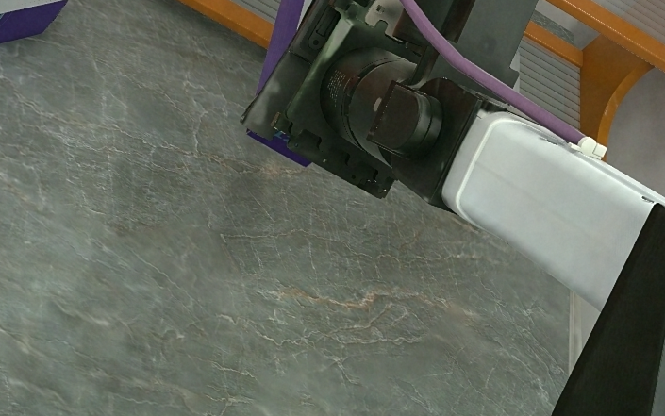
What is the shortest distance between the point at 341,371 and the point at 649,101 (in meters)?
0.439

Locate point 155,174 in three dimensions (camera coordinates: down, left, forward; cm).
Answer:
(-2.2, 11.8, 121.8)

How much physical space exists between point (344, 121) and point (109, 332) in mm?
215

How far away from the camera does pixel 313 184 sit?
4.277 feet

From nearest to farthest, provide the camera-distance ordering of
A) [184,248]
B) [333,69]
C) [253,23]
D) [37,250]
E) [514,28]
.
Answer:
[514,28] < [333,69] < [37,250] < [184,248] < [253,23]

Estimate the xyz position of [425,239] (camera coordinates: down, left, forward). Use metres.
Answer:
(0.023, -0.068, 1.343)

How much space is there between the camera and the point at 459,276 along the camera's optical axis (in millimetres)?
1342

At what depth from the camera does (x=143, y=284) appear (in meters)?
1.161

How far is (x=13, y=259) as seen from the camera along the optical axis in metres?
1.111

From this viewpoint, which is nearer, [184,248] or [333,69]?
[333,69]

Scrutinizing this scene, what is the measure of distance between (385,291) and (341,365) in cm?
8.4

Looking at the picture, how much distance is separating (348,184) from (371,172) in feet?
0.763

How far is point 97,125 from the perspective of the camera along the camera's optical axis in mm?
1212

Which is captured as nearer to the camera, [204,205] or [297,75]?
[297,75]

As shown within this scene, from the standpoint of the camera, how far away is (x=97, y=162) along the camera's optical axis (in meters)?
1.194

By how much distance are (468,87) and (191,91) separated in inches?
14.34

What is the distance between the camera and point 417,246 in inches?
52.46

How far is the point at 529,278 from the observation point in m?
1.388

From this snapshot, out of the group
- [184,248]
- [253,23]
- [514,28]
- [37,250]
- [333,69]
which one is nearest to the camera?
[514,28]

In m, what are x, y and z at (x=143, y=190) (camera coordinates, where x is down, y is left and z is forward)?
(-0.012, 0.124, 1.205)

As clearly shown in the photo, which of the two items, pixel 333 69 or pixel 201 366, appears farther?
pixel 201 366

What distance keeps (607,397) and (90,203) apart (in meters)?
0.536

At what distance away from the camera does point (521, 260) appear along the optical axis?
1.393m
